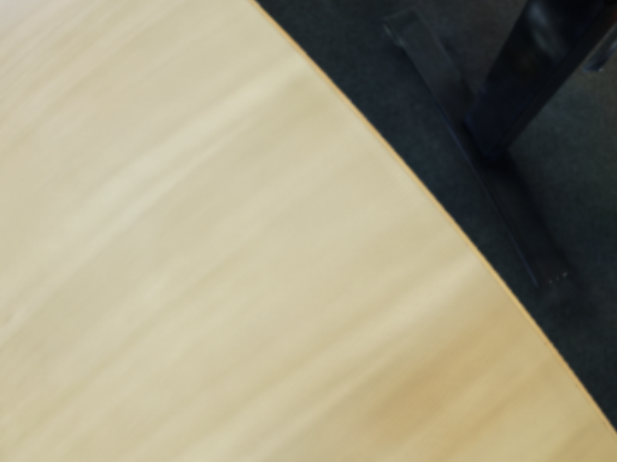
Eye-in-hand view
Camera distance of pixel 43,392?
26.9cm
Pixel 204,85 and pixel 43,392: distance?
18.4cm
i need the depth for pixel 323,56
108.5cm
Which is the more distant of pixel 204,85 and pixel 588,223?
pixel 588,223
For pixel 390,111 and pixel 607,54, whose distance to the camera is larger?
pixel 390,111
